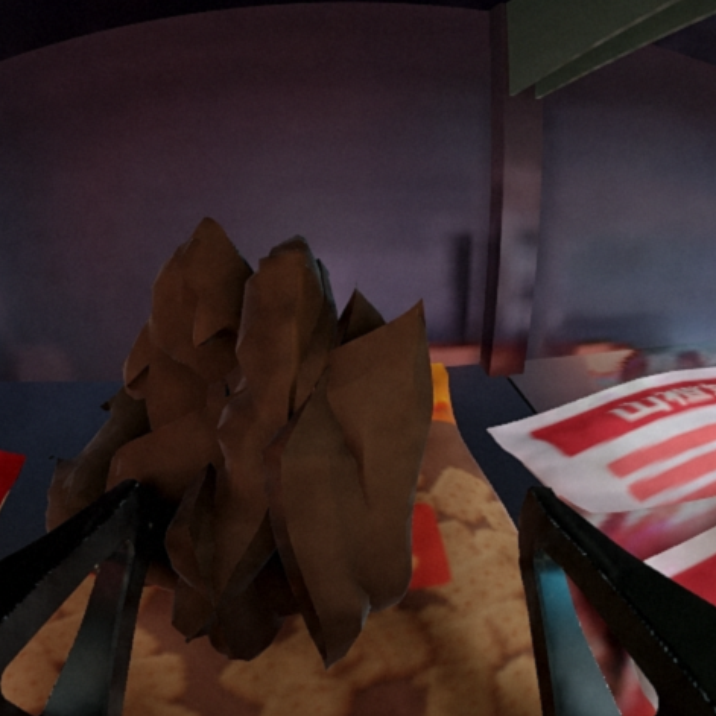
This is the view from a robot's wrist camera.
Q: Distance of the spot at pixel [365, 654] relative to the spot at pixel [365, 470] (cm)?
A: Around 6.8 cm, point to point.
Q: Please tell me the depth of the spot at pixel [402, 604] as seen from the camera. I need it in cm.
A: Estimated at 12.0 cm.
Q: Estimate how far the spot at pixel [297, 563] lies from the spot at pixel [70, 620] in the physical scene. I need it in cm.
A: It's about 9.4 cm.
Q: What's the z-distance of the spot at pixel [365, 654] from the camera (cm)?
A: It's about 10.4 cm away.
Q: What distance separates the spot at pixel [309, 649] from the spot at pixel [268, 611] (cm)?
A: Straight line: 2.4 cm.
